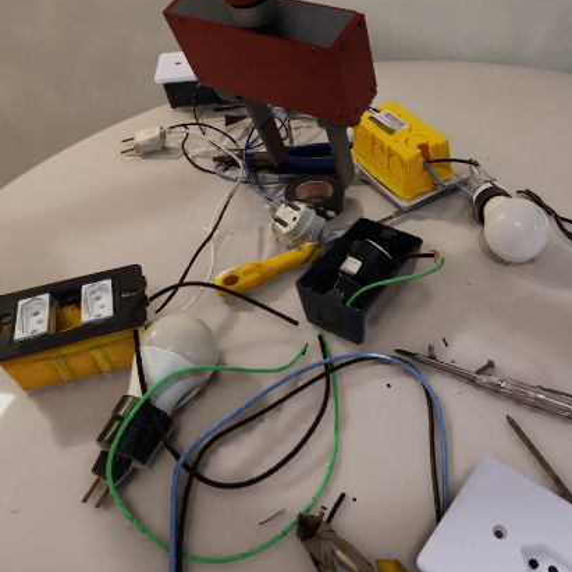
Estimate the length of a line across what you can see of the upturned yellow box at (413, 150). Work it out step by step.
True size ≈ 8.3 cm
Endpoints: (384, 190), (431, 127)
Apparent size = √((431 − 384)² + (190 − 127)²) = 79 px
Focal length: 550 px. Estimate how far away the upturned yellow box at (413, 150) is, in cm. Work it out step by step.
Depth = focal length × true size ÷ apparent size = 550 × 8.3 ÷ 79 = 57.8 cm
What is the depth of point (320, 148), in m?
0.664
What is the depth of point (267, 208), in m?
0.606
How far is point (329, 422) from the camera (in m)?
0.413
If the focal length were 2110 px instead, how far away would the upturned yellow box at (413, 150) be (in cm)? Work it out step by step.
Depth = focal length × true size ÷ apparent size = 2110 × 8.3 ÷ 79 = 221.7 cm
